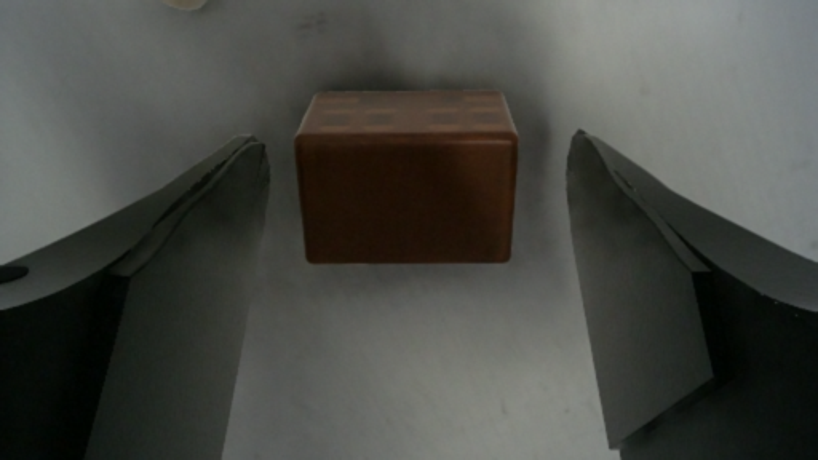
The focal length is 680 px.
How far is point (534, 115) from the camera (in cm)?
16.7
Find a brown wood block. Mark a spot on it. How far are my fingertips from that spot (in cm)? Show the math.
Where the fingertips would meet: at (417, 129), depth ≈ 14.0 cm
Brown wood block: at (433, 203), depth ≈ 14.3 cm
Ahead = object depth - fingertip depth = 14.3 - 14.0 = 0.3 cm
Right of the fingertips ≈ 0.3 cm
Down from the fingertips ≈ 1.5 cm
Straight-line distance = √(ahead² + right² + down²) = √(0.3² + 0.3² + 1.5²) = 1.6 cm
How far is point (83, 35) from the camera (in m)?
0.160
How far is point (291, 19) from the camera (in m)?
0.157
